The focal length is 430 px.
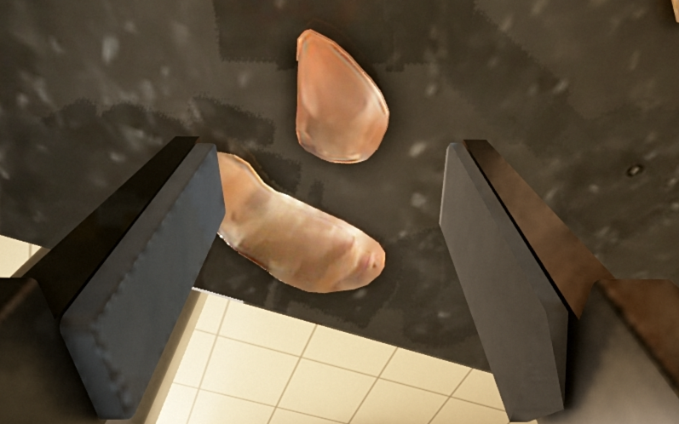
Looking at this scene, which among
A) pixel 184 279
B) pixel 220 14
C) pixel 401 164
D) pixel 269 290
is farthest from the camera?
pixel 269 290

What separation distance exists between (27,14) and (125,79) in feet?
0.09

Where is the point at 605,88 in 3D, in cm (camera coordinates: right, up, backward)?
(8.0, 3.7, -12.7)

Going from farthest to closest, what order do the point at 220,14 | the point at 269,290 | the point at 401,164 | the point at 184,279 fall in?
the point at 269,290, the point at 401,164, the point at 220,14, the point at 184,279

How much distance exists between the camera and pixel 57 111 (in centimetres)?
13.4

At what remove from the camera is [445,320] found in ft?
0.58

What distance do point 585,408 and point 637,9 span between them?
0.406ft

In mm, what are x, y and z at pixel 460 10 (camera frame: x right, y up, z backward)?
(33, 55, -118)

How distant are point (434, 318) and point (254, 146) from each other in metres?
0.10

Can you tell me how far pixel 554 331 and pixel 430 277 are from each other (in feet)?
0.42

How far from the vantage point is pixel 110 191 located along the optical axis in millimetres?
148

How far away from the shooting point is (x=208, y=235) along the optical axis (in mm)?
71

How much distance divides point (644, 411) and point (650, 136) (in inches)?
5.37

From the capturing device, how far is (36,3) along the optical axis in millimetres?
119

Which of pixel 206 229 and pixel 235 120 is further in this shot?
pixel 235 120

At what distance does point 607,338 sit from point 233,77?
0.12 metres

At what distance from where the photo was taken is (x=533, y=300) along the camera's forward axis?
4.1cm

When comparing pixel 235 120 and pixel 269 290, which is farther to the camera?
pixel 269 290

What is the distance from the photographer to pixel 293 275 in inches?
6.09

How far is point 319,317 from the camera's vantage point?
17.6 centimetres

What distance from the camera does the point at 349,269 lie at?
0.16 m

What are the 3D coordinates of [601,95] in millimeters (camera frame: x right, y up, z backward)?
(79, 35, -129)
